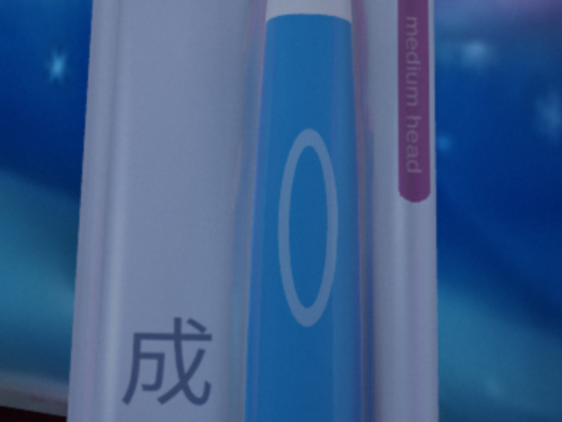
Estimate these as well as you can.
Could you estimate how far the point at x=13, y=165 is from the camera?
(A) 46.3 centimeters
(B) 83.5 centimeters
Answer:
A
Tell me how far into the scene the point at x=468, y=187 sits, measured from the camera.
(A) 10.0 centimeters
(B) 81.7 centimeters
(C) 20.1 centimeters
(D) 40.5 centimeters
Answer:
D
Measure how far the point at x=70, y=221 and the point at x=45, y=281 are from each other.
(A) 2.2 centimeters
(B) 3.6 centimeters
Answer:
B
What distance separates the point at x=474, y=125 from the camera?
(A) 20.6 centimeters
(B) 39.8 centimeters
Answer:
B
Let me know the depth of the point at x=70, y=221.
(A) 45.6 centimeters
(B) 27.8 centimeters
Answer:
A
Tell me the distance between the point at x=474, y=125 and the point at x=33, y=13.
(A) 18.6 centimeters
(B) 8.6 centimeters
Answer:
A
Tell me how far into the scene the point at x=61, y=158 sits, measured from the camera.
(A) 193.9 centimeters
(B) 21.7 centimeters
(C) 45.0 centimeters
(D) 93.4 centimeters
Answer:
C
